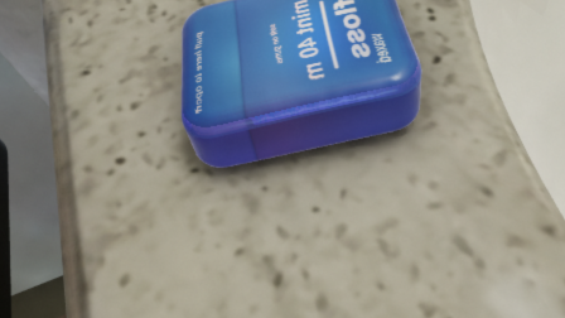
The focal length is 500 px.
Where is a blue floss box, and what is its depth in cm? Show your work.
Pixel: (241, 63)
Opposite edges: (181, 93), (412, 43)
Size in pixels = sqrt((412 - 181)**2 + (93 - 43)**2) = 236 px
Real size ~ 5.0 cm
Distance from the camera = focal length * real size / size in pixels = 500 * 5.0 / 236 = 10.6 cm
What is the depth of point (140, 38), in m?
0.15
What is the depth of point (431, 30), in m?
0.13
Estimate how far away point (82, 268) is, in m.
0.11
